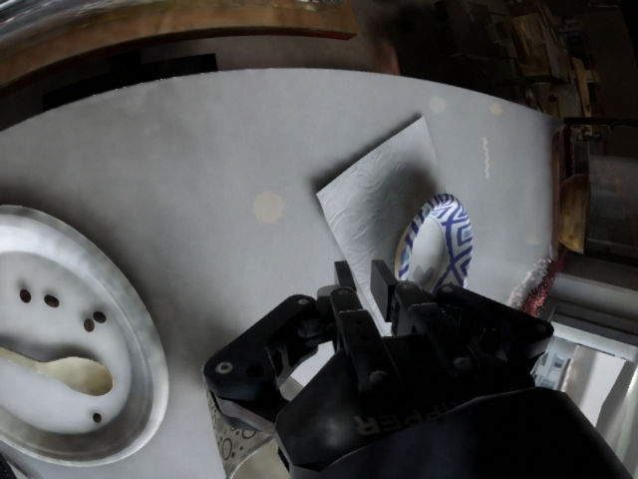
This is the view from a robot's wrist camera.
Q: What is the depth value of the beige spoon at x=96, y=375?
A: 0.149 m
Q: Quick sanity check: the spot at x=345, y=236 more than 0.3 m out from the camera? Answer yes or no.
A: No
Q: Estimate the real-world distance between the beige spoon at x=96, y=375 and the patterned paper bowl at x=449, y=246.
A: 0.403 m
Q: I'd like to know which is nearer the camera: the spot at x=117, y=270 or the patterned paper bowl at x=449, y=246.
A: The spot at x=117, y=270
